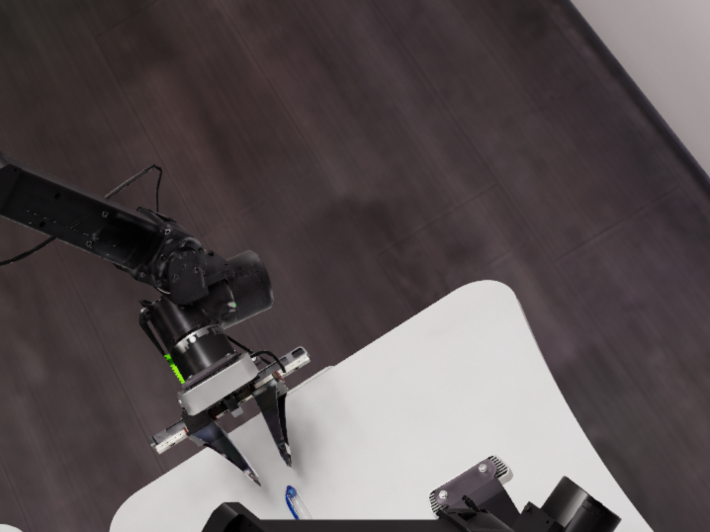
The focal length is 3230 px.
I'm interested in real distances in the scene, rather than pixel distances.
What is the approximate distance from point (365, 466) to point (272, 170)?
4.943ft

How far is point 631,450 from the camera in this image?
12.730 feet

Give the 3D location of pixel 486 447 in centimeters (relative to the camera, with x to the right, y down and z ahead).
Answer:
(12.3, 17.0, 302.3)

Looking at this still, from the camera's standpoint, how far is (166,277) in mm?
3058

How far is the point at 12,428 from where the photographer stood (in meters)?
4.39

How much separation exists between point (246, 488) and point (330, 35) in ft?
5.49

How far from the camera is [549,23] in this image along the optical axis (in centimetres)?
450.8

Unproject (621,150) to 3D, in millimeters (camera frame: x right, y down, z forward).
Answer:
(351, -152, 4261)

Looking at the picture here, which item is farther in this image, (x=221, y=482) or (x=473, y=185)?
(x=473, y=185)

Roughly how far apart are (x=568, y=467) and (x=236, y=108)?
5.904 feet

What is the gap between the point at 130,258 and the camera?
303.0 cm

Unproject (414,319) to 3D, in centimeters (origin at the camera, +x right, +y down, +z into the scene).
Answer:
(5.9, 5.3, 318.7)

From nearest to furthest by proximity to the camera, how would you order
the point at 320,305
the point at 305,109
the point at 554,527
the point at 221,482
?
the point at 554,527, the point at 221,482, the point at 320,305, the point at 305,109

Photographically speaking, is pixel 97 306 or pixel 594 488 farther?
pixel 97 306

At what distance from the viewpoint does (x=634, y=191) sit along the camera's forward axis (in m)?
4.20

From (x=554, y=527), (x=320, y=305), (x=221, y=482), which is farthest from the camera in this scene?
(x=320, y=305)

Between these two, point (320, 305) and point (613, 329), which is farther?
point (320, 305)

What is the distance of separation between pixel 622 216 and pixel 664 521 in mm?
536

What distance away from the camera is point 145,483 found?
13.780ft

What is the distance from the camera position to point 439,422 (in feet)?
10.08

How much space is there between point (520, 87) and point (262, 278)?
1382mm

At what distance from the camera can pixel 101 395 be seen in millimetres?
4359

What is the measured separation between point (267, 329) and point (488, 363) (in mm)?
1234
